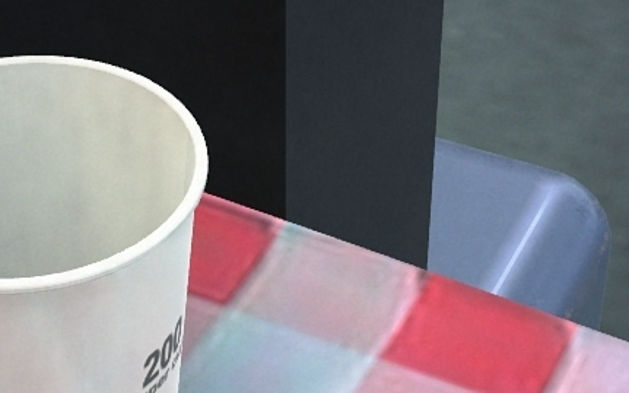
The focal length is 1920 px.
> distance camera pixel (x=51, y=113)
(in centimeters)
41.1 centimetres.
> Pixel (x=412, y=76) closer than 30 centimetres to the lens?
No.
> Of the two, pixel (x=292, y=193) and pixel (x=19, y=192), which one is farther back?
Pixel (x=292, y=193).
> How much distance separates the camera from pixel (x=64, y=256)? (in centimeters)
43.1 centimetres.
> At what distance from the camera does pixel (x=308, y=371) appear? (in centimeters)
45.6 centimetres.
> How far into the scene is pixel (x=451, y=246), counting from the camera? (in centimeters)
116.5 centimetres.
